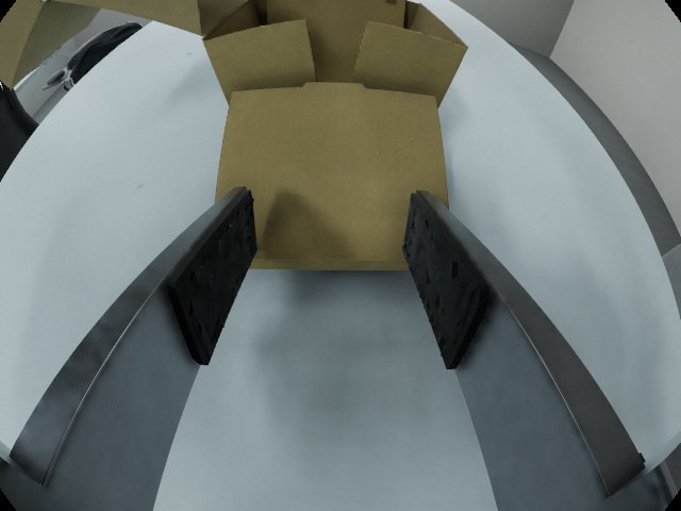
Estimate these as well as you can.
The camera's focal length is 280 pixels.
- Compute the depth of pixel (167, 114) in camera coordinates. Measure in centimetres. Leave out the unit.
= 19.0
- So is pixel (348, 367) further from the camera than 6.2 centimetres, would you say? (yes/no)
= Yes
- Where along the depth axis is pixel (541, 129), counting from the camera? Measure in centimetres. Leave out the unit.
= 20.6
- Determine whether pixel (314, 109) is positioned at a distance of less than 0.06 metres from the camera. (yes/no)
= No
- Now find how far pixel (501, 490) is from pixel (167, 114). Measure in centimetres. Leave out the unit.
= 28.3
